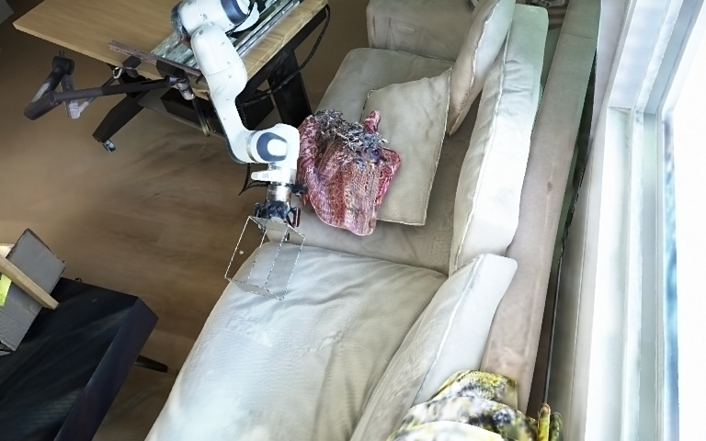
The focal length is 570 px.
does the clear box @ (262, 244) sit further than 3.1m away from the lens Answer: No
Of the red patterned blanket @ (335, 178) and the couch back cushion @ (472, 222), is the latter farther from the camera? Answer: No
i need the depth for point (302, 203)
(Unit: metres) Answer: Approx. 1.88m
Estimate the camera's range to point (467, 33). (Unit: metres) Answer: Approx. 1.75m
How far off is the red patterned blanket @ (335, 178) from the clear box @ (262, 244)? (Unit: metres) Answer: Approx. 0.32m
Give the 3D distance separating point (525, 40) and the couch back cushion @ (472, 222). (Unit: metres) Answer: Approx. 0.70m
In this photo, does point (507, 92) lie less than 3.1m from the point the shot was taken from? Answer: Yes
depth from camera for point (242, 6)
(Unit: metres) Answer: Approx. 1.52m
